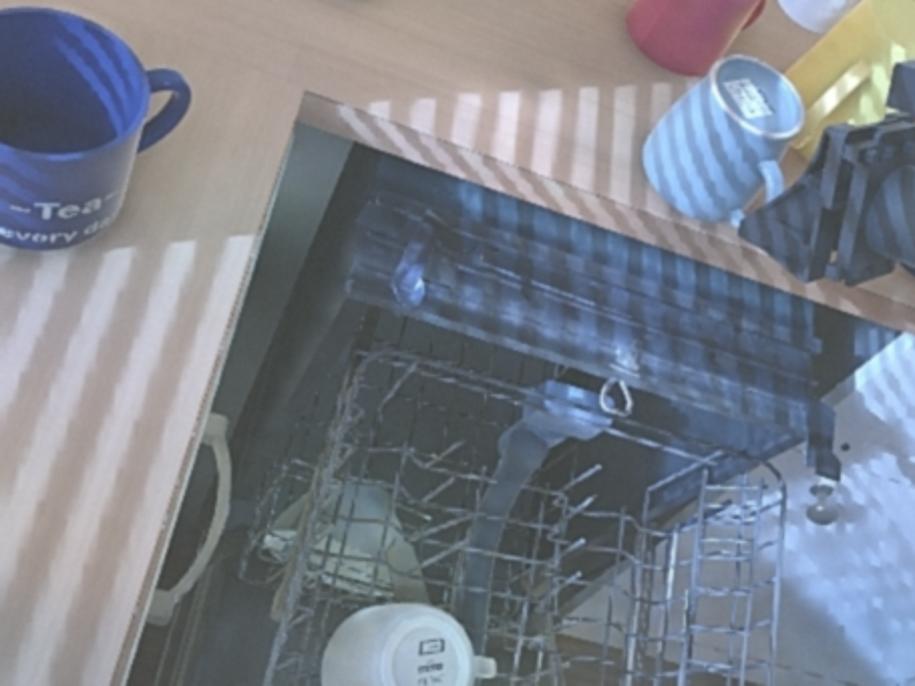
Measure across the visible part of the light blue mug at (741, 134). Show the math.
Actual size ≈ 11.9 cm
Opposite edges: (673, 205), (792, 83)
Size in the image = √((792 − 673)² + (205 − 83)²) = 170 px
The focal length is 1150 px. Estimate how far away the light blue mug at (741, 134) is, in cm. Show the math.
Distance = focal length × actual size / size in the image = 1150 × 11.9 / 170 = 80.5 cm
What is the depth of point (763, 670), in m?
1.55
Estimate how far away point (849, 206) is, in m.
0.70
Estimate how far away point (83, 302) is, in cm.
61.9
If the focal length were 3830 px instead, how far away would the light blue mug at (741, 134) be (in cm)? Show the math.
Distance = focal length × actual size / size in the image = 3830 × 11.9 / 170 = 268.1 cm
